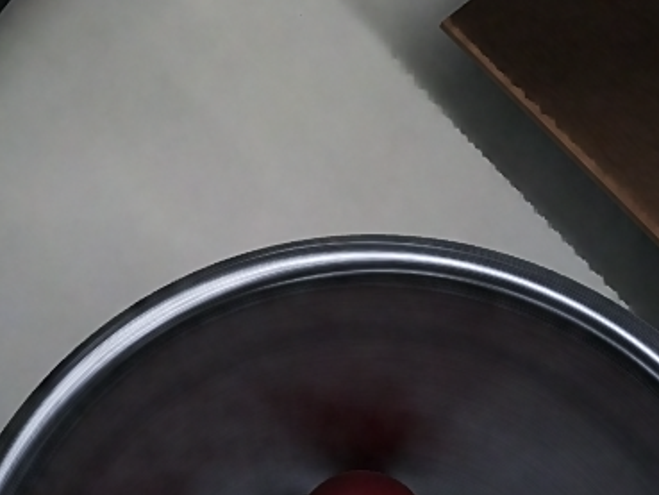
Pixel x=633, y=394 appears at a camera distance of 10.8 cm.
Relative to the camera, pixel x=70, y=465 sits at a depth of 10.8 cm.
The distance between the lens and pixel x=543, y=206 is 25.6 cm.
